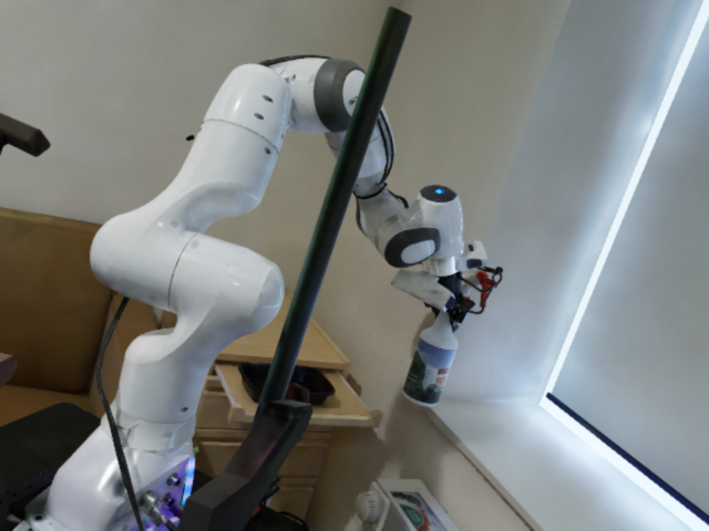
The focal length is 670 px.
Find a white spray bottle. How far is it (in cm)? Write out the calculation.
Location: (431, 371)
Edge pixels: (414, 351), (451, 364)
Span in the image = √((451 − 414)² + (364 − 351)²) = 39 px
Physical span ≈ 8.7 cm
Depth = focal length × physical span ÷ span in the image = 670 × 8.7 ÷ 39 = 149.5 cm
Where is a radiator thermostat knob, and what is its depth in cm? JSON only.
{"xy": [367, 512], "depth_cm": 145.4}
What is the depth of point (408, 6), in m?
2.04
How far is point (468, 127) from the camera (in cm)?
165.5
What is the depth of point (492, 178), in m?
1.54
